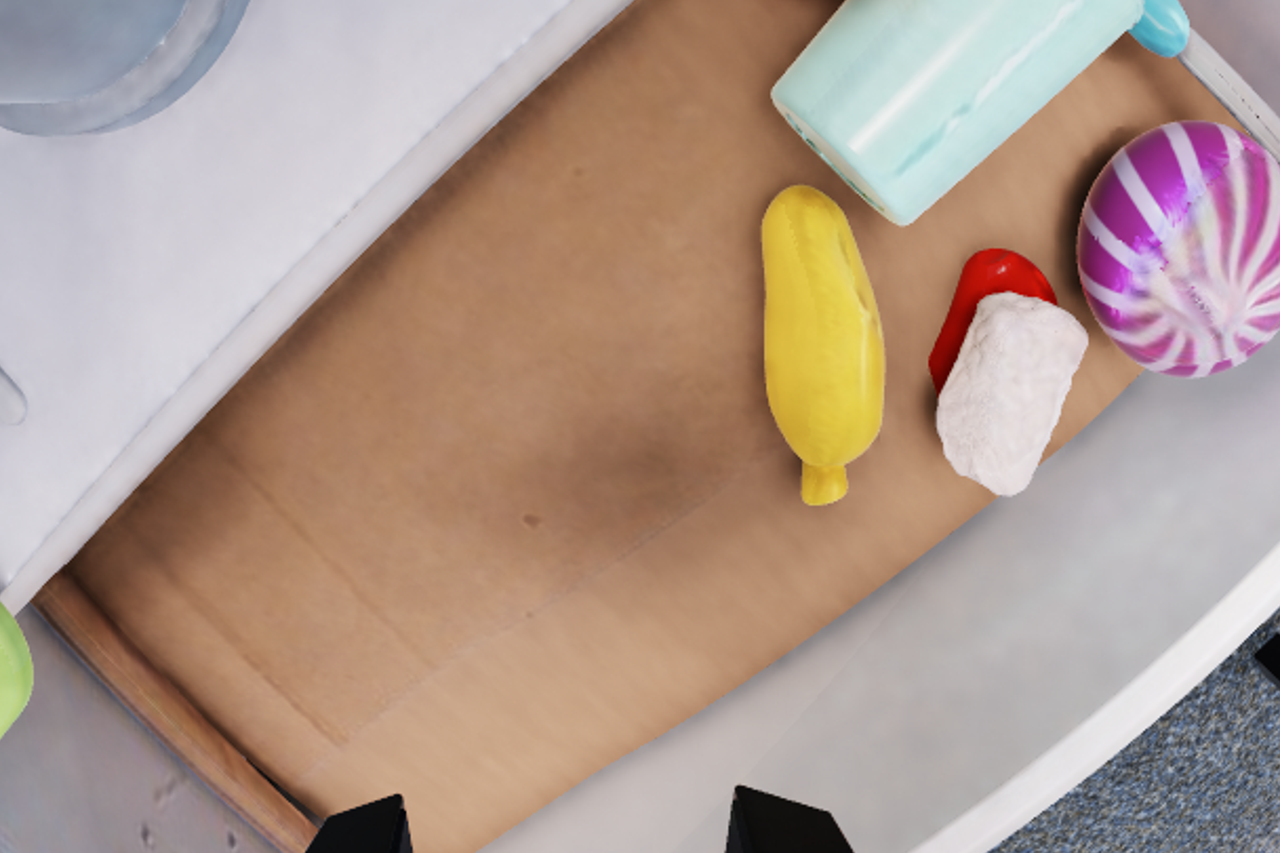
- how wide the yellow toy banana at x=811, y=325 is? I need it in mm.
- Maybe 25 millimetres.
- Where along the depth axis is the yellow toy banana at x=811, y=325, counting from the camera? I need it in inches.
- About 7.2 inches.
